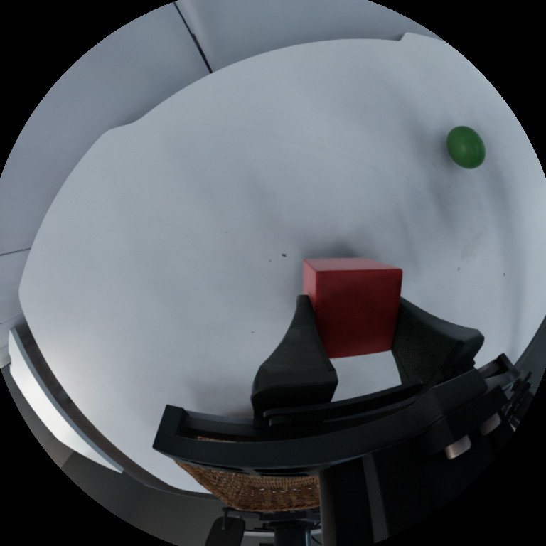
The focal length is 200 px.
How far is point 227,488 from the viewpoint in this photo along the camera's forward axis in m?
0.172

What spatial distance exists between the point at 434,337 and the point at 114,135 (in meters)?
0.301

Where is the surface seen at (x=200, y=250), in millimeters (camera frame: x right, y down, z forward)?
(-57, -18, 149)

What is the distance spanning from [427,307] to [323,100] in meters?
0.213

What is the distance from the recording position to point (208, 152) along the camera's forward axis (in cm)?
13.3

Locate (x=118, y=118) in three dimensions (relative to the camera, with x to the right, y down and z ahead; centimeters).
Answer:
(-17.0, -17.0, 12.3)

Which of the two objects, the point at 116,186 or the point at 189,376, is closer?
the point at 116,186

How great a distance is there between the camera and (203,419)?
2.13 inches

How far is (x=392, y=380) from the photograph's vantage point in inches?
6.74

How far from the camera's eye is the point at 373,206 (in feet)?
0.453

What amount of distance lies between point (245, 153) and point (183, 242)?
8.6cm

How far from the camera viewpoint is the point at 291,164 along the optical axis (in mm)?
134

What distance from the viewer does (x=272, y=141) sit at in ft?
0.428

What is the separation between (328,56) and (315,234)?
0.190 m

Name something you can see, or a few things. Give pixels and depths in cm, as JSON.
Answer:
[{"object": "green ball", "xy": [457, 143], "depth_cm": 9.4}, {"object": "red cube", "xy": [346, 305], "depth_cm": 9.3}]

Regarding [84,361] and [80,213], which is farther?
[84,361]

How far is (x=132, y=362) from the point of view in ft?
0.583

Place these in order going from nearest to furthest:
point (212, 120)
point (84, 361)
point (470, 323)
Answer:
point (212, 120) < point (470, 323) < point (84, 361)
